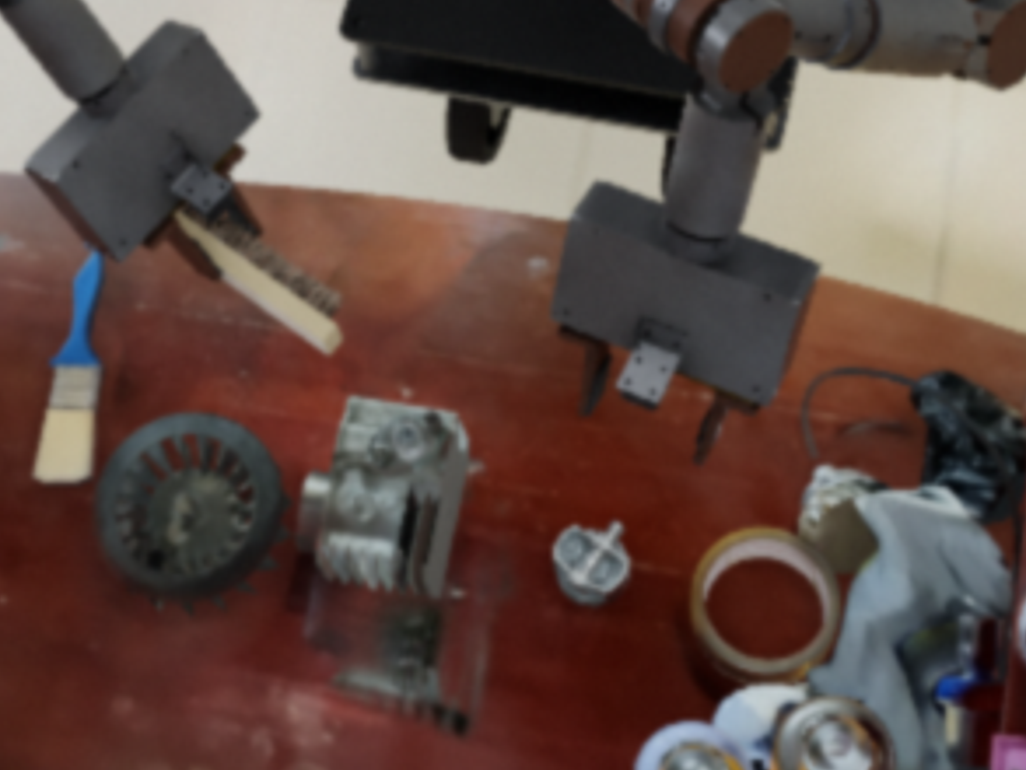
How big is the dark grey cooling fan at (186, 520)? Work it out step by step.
Actual size ≈ 13.5 cm
Endpoints: (124, 584), (263, 444)
Apparent size = sqrt((263 - 124)^2 + (584 - 444)^2) = 197 px
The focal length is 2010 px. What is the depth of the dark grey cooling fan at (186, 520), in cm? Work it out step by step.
Depth = focal length * actual size / apparent size = 2010 * 13.5 / 197 = 137.7 cm
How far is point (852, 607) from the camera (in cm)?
127.1
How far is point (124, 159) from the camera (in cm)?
132.5
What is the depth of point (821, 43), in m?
1.171
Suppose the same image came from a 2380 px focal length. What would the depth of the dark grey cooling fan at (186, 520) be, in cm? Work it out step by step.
Depth = focal length * actual size / apparent size = 2380 * 13.5 / 197 = 163.1 cm
